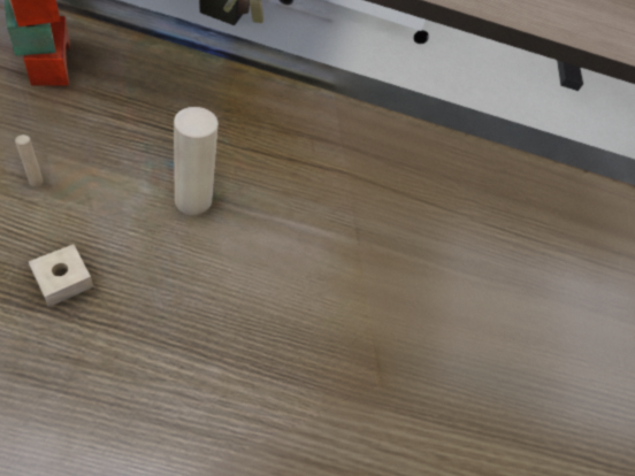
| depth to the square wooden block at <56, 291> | 35.5 cm |
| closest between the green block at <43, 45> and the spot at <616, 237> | the green block at <43, 45> |
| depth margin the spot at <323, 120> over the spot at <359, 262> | 7.9 cm |
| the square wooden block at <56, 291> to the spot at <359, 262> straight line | 21.5 cm |
